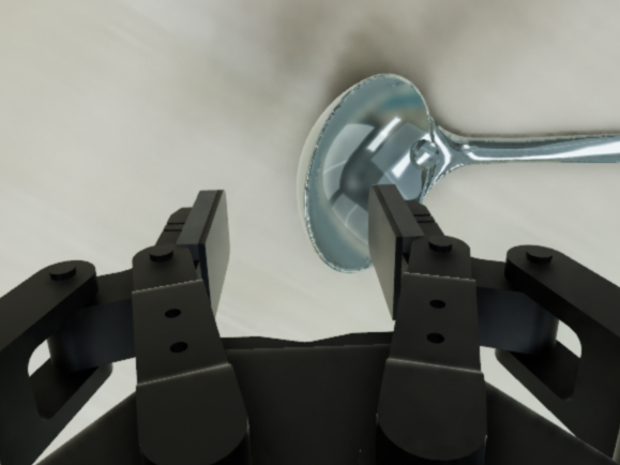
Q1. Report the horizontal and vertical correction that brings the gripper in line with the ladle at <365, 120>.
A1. 1.1 inches right and 0.6 inches up, then it's aligned.

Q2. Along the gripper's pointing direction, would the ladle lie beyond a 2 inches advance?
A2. yes

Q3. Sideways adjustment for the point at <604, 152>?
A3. Estimate: 4.9 inches right.

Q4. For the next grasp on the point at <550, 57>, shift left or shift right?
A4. From what I can see, right.

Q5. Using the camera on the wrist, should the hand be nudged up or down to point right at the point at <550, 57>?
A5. Nudge it up.

